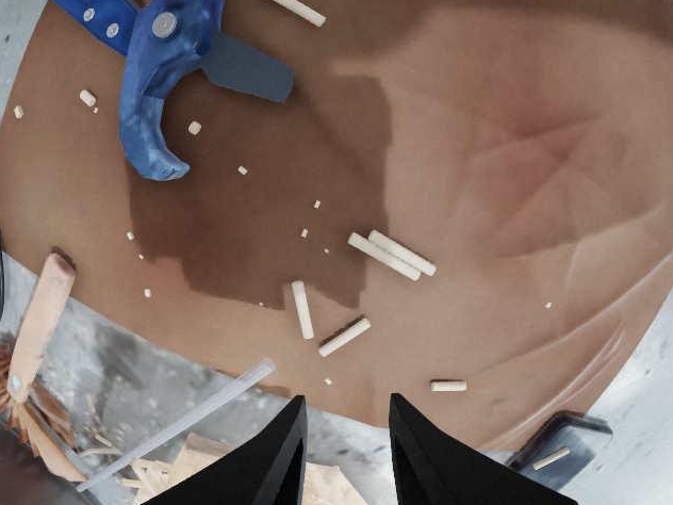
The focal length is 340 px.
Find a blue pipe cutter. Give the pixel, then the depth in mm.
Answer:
(152,56), 95 mm

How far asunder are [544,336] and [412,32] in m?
0.153

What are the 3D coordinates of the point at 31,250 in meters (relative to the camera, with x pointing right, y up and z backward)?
(-0.175, 0.001, -0.140)

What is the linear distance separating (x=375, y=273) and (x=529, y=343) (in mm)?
89

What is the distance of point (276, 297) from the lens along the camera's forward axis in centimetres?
14.5

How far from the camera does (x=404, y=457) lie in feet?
0.294

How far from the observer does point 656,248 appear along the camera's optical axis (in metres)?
0.134

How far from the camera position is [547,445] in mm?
166

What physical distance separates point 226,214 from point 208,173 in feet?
0.062

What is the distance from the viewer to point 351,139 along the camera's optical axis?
0.122 meters

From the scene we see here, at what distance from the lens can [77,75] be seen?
0.113 metres

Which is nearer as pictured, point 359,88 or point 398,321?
point 359,88

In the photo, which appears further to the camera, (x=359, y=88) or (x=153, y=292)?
(x=153, y=292)

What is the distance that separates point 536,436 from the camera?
176 mm

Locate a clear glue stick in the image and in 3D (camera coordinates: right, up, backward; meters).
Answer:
(255, 375), at (-0.039, -0.058, -0.151)

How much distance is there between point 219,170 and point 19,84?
0.140 m

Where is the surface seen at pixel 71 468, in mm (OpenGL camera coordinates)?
(-210, -171, -173)

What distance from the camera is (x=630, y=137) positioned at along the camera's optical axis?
119mm
